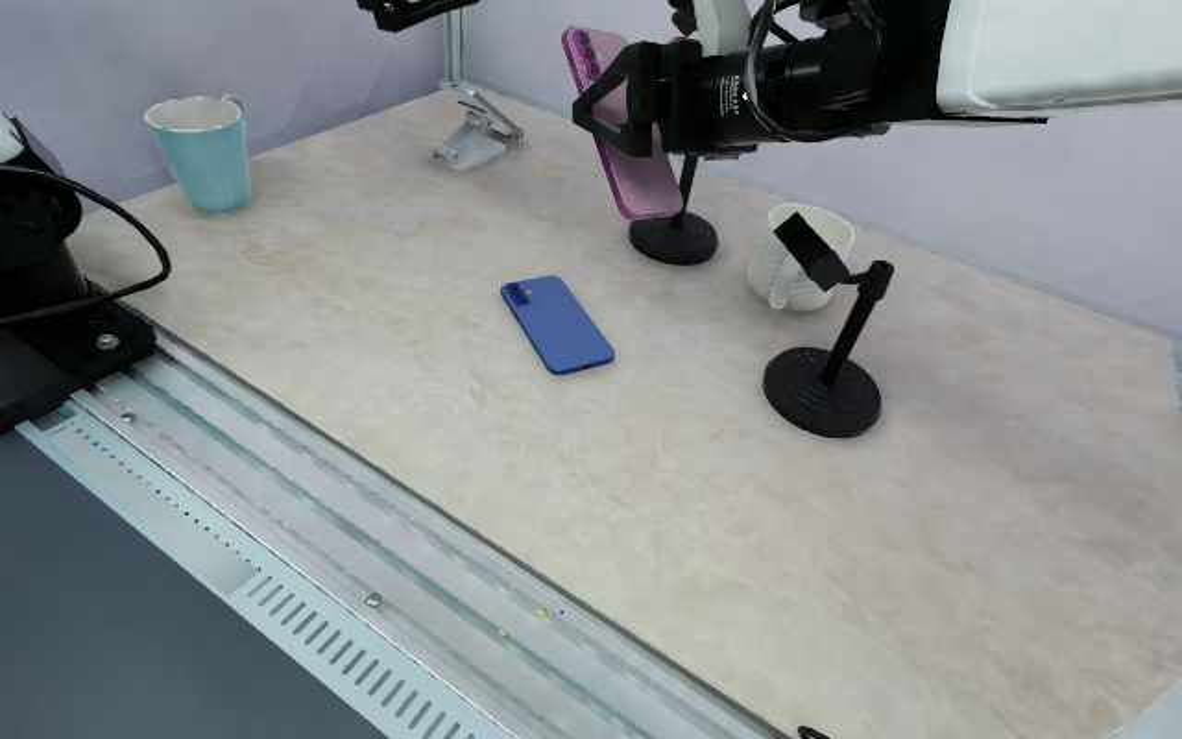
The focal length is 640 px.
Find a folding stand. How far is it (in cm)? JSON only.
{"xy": [475, 150], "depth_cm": 92.9}
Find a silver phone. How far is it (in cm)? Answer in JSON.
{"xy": [479, 102], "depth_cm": 85.6}
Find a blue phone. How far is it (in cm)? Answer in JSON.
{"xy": [534, 305], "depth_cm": 67.3}
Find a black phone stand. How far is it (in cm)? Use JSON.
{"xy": [850, 396], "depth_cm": 60.8}
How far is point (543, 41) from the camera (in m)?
1.06
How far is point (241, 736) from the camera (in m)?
0.36
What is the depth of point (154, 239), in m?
0.49
